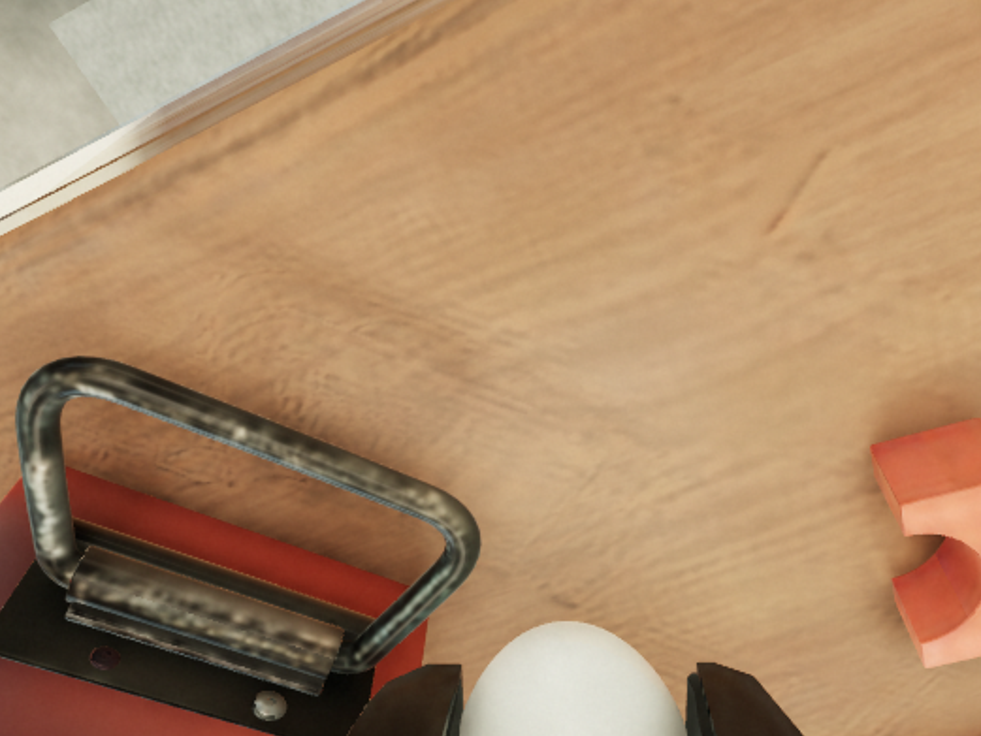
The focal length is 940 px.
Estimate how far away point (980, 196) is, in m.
0.21
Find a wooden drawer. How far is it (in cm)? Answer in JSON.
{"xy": [238, 640], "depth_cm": 22.0}
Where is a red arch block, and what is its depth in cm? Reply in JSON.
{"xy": [949, 501], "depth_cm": 22.6}
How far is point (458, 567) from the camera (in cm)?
21.7
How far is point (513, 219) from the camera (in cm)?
21.3
